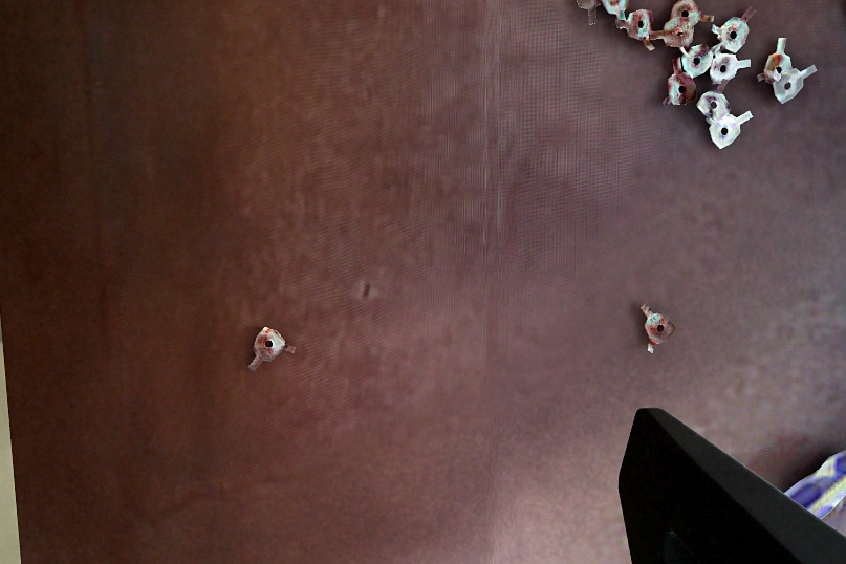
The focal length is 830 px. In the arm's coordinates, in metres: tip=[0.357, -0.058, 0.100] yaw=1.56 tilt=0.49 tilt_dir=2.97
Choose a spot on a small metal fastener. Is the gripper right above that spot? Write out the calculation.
Small metal fastener: at (734, 44)
Spot straight below the gripper: (287, 295)
Gap right in the image ≈ 0.136 m
Gap up in the image ≈ 0.075 m
Image right, in the arm's axes = (cos(yaw), sin(yaw)) = (cos(1.56), sin(1.56)) = (0.011, 1.000)
Image up, in the arm's axes = (-sin(yaw), cos(yaw)) = (-1.000, 0.011)
Move = gap right × image right + gap up × image up = 0.136 × (0.011, 1.000) + 0.075 × (-1.000, 0.011) = (-0.074, 0.137) m
New position = tip + move = (0.357, -0.058) + (-0.074, 0.137) = (0.283, 0.079) m
Distance to move = √((-0.074)² + 0.137²) = 0.156 m
Lined up (within 0.02 m)? 0.156 ≥ 0.02, so no
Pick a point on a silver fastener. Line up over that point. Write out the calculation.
Silver fastener: at (794, 78)
Spot straight below the gripper: (287, 295)
Gap right in the image ≈ 0.154 m
Gap up in the image ≈ 0.066 m
Image right, in the arm's axes = (cos(yaw), sin(yaw)) = (cos(1.56), sin(1.56)) = (0.011, 1.000)
Image up, in the arm's axes = (-sin(yaw), cos(yaw)) = (-1.000, 0.011)
Move = gap right × image right + gap up × image up = 0.154 × (0.011, 1.000) + 0.066 × (-1.000, 0.011) = (-0.064, 0.155) m
New position = tip + move = (0.357, -0.058) + (-0.064, 0.155) = (0.293, 0.097) m
Distance to move = √((-0.064)² + 0.155²) = 0.168 m
Already lined up (within 0.02 m)? 0.168 ≥ 0.02, so no
